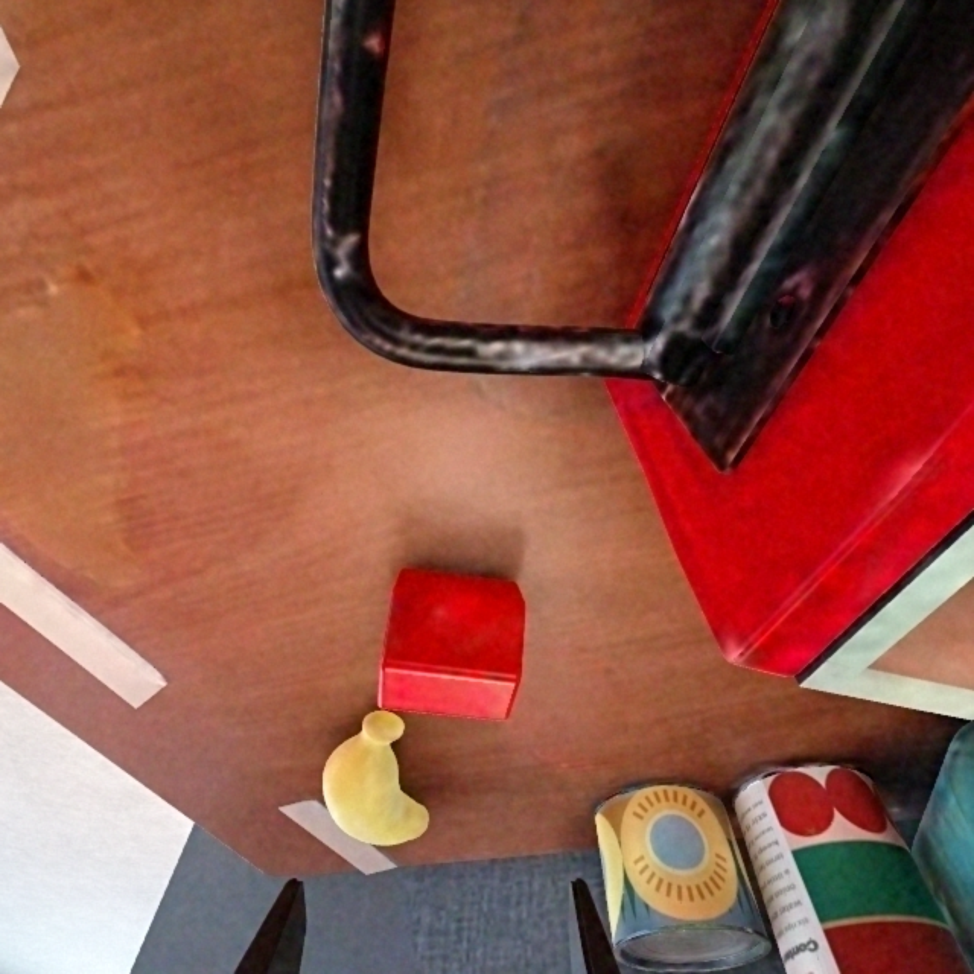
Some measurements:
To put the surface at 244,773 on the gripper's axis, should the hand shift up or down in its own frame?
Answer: The gripper should go down.
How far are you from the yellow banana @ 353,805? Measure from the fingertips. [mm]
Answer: Looks like 128 mm.
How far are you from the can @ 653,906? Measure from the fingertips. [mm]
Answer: Looks like 164 mm.
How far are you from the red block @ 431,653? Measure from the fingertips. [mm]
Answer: Looks like 53 mm.
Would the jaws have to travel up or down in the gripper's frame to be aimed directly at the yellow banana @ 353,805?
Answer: Move the gripper down.
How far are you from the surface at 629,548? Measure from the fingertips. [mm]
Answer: Looks like 102 mm.
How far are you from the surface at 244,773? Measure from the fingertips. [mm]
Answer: Looks like 191 mm.
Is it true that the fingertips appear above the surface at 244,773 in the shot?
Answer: No.
